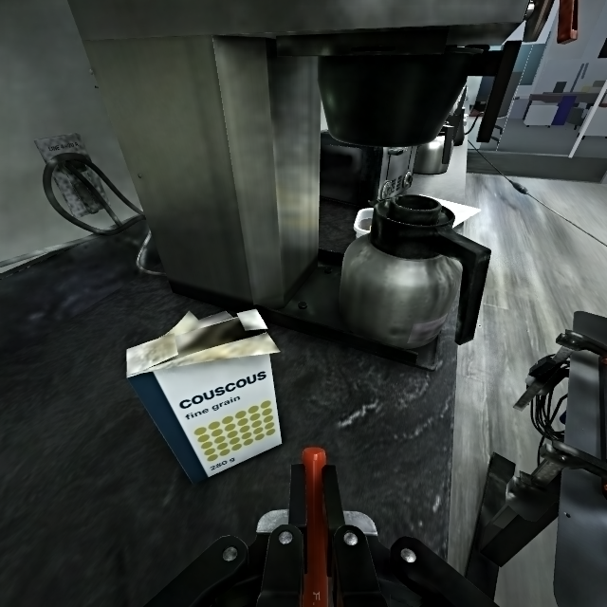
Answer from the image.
**Question:** Of the silver coffee pot at [413, 295] and the spot at [149, 353], which one is farther from the camera?
**Answer:** silver coffee pot at [413, 295]

**Question:** Which has the lower depth value, the white food carton at [215, 368] or the spot at [463, 414]?
**Answer:** white food carton at [215, 368]

**Question:** Can you tell how far the spot at [517, 397] is from the camera? Use m. Digits only.
**Answer:** 1.323

**Question:** What distance separates the spot at [409, 491] from the camera? Use m. Digits only.
**Answer:** 0.276

**Question:** Say how far the silver coffee pot at [413, 295] is from the white food carton at [215, 368]. Use m. Digits only.
**Answer:** 0.245

**Question:** Along the camera's viewing axis, how much farther is the spot at [42, 392] than the spot at [77, 541]? Use m. Digits only.
**Answer:** 0.123

